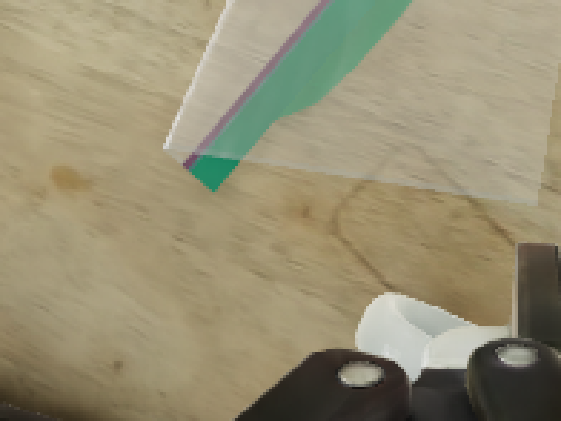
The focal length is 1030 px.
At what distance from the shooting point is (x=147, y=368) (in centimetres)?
36.3

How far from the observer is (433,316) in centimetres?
30.8

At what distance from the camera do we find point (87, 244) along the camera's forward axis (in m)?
0.36

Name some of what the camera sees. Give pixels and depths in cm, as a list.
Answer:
- zip bag (324, 32): 33.9 cm

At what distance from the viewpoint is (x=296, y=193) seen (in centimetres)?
34.8

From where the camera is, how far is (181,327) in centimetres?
35.9

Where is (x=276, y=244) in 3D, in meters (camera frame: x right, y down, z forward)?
(-0.001, 0.012, 0.351)

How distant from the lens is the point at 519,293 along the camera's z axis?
14.2 centimetres

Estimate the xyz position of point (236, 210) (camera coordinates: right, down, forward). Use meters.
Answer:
(-0.014, 0.000, 0.353)

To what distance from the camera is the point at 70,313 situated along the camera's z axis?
36.8 centimetres

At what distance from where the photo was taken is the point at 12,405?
0.37 m
